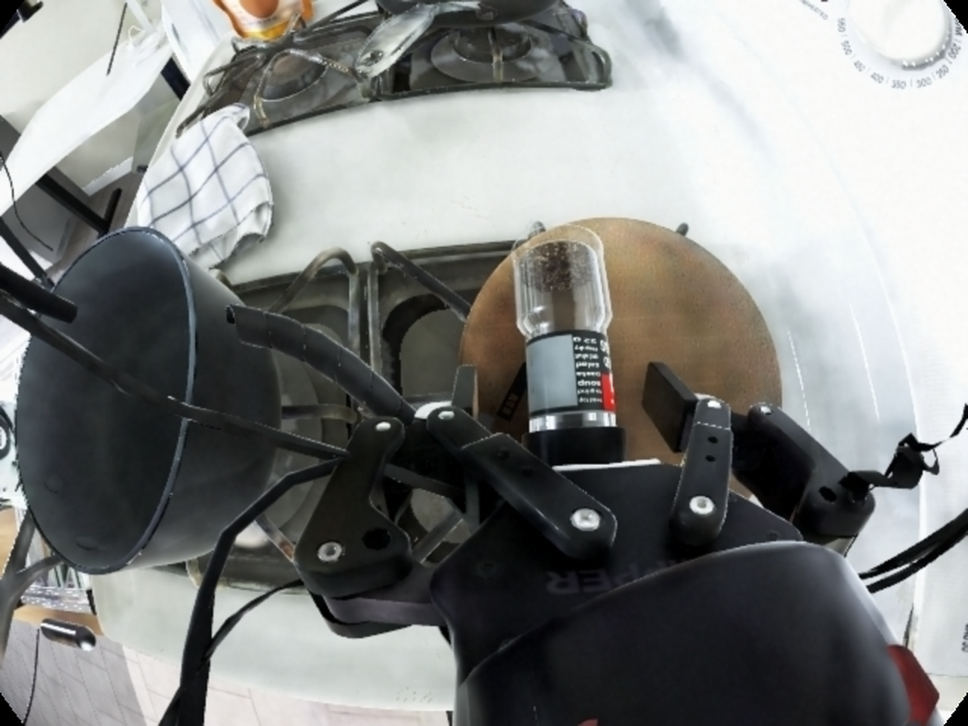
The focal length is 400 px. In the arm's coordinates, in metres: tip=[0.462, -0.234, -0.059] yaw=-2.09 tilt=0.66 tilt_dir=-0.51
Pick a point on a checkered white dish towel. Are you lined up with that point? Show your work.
Checkered white dish towel: pixel (224, 174)
Where the gripper would land, going straight down: (557, 381)
Error right in the image: about -0.238 m
Error up in the image: about 0.177 m
Image right, in the arm's axes = (cos(yaw), sin(yaw)) = (cos(-2.09), sin(-2.09)) = (-0.496, -0.868)
Image up, in the arm's axes = (-sin(yaw), cos(yaw)) = (0.868, -0.496)
Move = error right * image right + error up * image up = -0.238 * (-0.496, -0.868) + 0.177 * (0.868, -0.496) = (0.272, 0.119) m
New position = tip + move = (0.462, -0.234) + (0.272, 0.119) = (0.734, -0.115) m
Distance to move = sqrt(0.272^2 + 0.119^2) = 0.297 m
Lined up (within 0.02 m)? 0.297 >= 0.02, so no
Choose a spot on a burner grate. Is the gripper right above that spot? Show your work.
Burner grate: pixel (223, 91)
Where the gripper would land, going straight down: (557, 381)
Error right in the image: about -0.292 m
Error up in the image: about 0.306 m
Image right, in the arm's axes = (cos(yaw), sin(yaw)) = (cos(-2.09), sin(-2.09)) = (-0.496, -0.868)
Image up, in the arm's axes = (-sin(yaw), cos(yaw)) = (0.868, -0.496)
Move = error right * image right + error up * image up = -0.292 * (-0.496, -0.868) + 0.306 * (0.868, -0.496) = (0.410, 0.102) m
New position = tip + move = (0.462, -0.234) + (0.410, 0.102) = (0.872, -0.132) m
Distance to move = sqrt(0.410^2 + 0.102^2) = 0.422 m
Lined up (within 0.02 m)? 0.422 >= 0.02, so no
